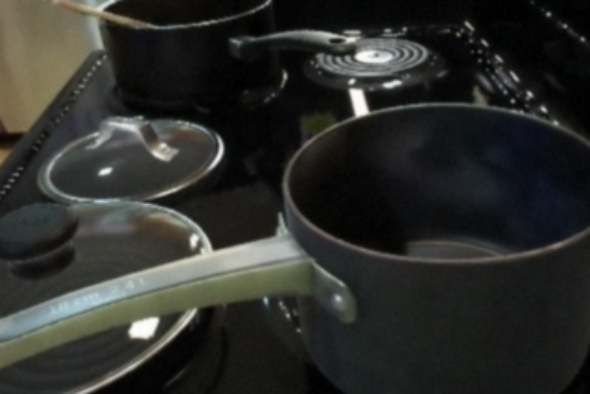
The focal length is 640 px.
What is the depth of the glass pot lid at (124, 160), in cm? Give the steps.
True size: about 17.5 cm
Edges: (45, 162), (221, 158)
Size in the image = sqrt((221 - 45)^2 + (162 - 158)^2) = 176 px
Depth = focal length * true size / size in the image = 640 * 17.5 / 176 = 63.6 cm
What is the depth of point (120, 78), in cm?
74.5
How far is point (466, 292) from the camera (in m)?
0.281
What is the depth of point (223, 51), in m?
0.709
